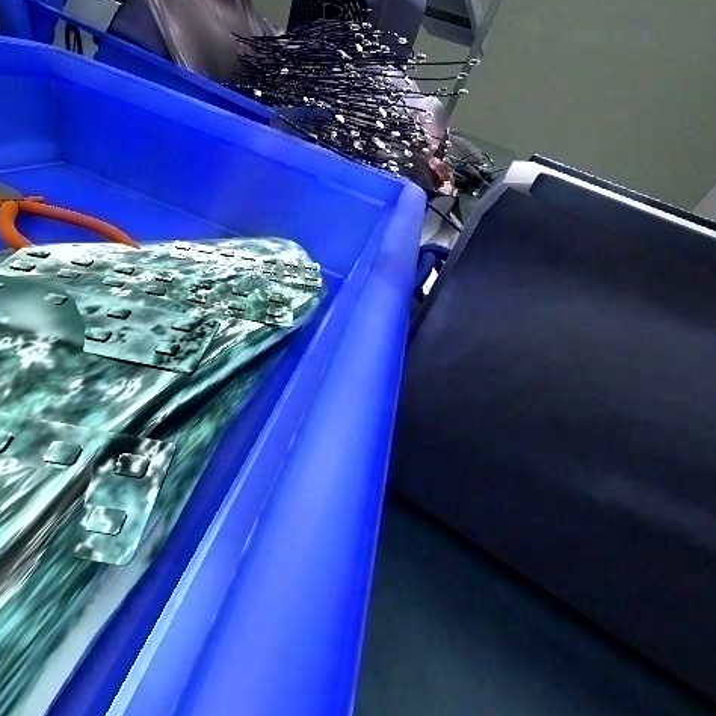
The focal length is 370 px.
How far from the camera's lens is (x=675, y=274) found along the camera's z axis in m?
0.067

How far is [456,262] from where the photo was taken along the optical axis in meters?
0.079

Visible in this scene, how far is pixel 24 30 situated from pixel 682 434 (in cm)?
55.2

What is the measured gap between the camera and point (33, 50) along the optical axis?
0.525 feet

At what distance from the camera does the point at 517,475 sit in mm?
99

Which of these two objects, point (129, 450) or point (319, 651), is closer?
point (319, 651)

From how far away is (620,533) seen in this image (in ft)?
0.319

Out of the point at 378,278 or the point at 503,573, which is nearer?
the point at 378,278

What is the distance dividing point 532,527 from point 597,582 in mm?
19

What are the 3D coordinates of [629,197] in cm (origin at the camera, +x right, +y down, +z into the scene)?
(9.3, -6.0, 13.1)

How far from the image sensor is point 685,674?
0.112m

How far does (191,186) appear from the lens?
19.6cm

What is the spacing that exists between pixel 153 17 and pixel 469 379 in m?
0.327

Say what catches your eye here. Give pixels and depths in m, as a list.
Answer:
- mottled rectangular strip (135, 476): 0.071 m

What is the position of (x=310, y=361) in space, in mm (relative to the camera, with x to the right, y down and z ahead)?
(-12, -1, 80)

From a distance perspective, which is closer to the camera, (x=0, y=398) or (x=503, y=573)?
(x=0, y=398)

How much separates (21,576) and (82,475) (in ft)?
0.054

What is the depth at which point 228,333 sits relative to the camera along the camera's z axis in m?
0.114
